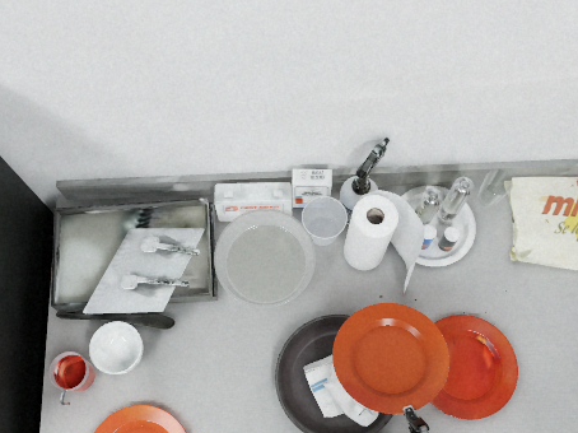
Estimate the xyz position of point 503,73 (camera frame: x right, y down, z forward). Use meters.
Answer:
(0.437, -0.292, 1.437)

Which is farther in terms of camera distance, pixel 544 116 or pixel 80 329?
pixel 80 329

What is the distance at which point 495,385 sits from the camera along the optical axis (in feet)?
5.742

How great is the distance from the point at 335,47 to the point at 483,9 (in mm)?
271

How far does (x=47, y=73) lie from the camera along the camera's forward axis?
4.459 ft

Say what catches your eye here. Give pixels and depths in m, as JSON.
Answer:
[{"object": "white paper towel roll", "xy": [367, 222], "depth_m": 1.612}, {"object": "white board", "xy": [157, 273], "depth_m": 1.746}, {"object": "clear plastic container", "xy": [247, 256], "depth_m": 1.858}, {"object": "orange-red plate", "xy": [374, 367], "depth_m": 1.576}, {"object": "measuring jug", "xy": [80, 369], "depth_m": 1.774}]

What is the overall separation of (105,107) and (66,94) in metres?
0.087

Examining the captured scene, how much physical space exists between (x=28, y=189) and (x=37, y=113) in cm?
40.5

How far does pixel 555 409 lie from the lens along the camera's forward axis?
1.740 m

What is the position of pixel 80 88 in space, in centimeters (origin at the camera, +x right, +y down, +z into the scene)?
(-42.3, -26.0, 141.8)

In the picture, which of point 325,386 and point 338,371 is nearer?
point 338,371

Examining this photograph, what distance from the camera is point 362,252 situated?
1723 mm

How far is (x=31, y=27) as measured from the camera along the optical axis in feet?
4.000

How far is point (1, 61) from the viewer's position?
131.5cm

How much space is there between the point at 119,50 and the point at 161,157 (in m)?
0.474

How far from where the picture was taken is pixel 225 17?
1218 millimetres

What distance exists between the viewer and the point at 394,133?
1.673 meters
